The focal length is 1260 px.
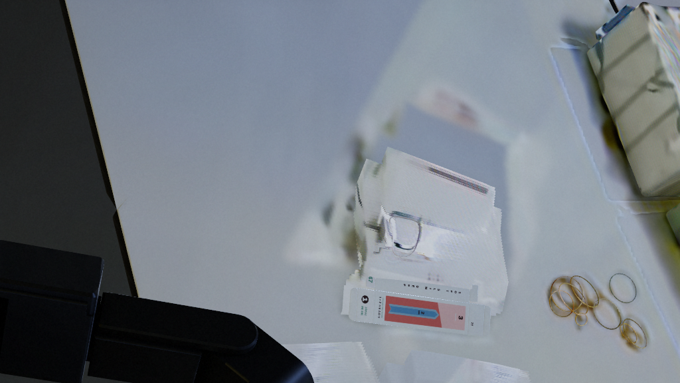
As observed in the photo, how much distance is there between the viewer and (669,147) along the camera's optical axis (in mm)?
2160

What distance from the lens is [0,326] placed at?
1166 mm

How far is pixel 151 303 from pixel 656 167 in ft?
4.066

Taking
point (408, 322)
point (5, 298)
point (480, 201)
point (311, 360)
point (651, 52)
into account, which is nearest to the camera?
point (5, 298)

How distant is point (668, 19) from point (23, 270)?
4.761 ft

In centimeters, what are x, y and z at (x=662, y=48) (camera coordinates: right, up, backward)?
(56.1, 24.9, -219.6)

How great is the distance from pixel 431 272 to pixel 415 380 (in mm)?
204

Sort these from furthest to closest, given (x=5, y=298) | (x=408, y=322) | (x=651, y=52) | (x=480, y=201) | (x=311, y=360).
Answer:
1. (x=651, y=52)
2. (x=480, y=201)
3. (x=408, y=322)
4. (x=311, y=360)
5. (x=5, y=298)

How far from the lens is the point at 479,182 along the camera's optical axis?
77.13 inches

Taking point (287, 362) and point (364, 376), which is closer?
point (287, 362)

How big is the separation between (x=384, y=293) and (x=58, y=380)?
698 mm

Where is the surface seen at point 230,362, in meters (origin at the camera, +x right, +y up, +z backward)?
(-0.103, -0.159, -1.180)

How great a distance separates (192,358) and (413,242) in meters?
0.711

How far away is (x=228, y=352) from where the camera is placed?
1182 mm

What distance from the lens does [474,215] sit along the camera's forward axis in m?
1.920

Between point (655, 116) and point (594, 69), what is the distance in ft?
0.594

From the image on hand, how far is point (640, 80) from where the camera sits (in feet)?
7.293

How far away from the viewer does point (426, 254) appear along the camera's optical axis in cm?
184.3

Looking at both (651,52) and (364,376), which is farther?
(651,52)

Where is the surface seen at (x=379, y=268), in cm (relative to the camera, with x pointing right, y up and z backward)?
(5.6, -11.0, -179.7)

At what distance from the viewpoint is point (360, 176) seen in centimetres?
190.0

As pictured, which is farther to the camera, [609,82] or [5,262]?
[609,82]

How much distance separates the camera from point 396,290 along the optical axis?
1.807 m
